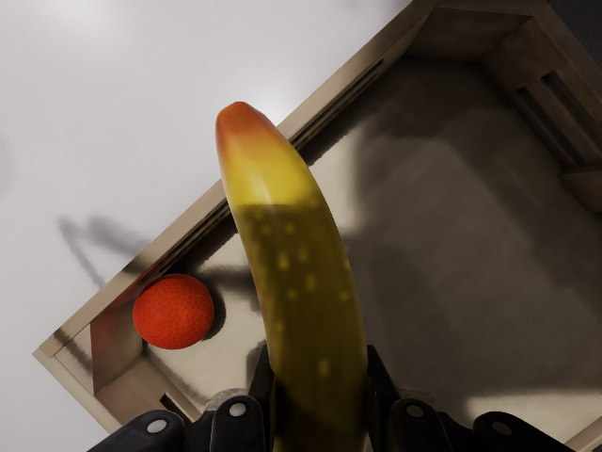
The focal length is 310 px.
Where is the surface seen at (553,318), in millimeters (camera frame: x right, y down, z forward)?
(163, 60, 199)

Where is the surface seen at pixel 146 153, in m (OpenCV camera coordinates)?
(-0.102, -0.048, 0.203)

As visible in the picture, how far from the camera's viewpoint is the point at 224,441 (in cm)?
6.9

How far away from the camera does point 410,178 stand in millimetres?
194

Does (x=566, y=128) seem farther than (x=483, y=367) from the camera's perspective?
No

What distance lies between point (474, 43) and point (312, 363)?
7.15 inches

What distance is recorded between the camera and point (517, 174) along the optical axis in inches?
7.54

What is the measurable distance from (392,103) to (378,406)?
167mm

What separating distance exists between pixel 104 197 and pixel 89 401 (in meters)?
0.122

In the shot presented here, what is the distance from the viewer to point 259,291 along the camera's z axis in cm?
10.1

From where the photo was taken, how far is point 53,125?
0.666 ft

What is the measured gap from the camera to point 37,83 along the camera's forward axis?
20.1 cm

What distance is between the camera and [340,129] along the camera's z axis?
19.2 cm

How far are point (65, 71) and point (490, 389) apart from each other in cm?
34.8

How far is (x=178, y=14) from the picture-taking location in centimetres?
19.4

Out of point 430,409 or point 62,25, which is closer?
point 430,409

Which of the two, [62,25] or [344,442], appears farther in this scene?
[62,25]
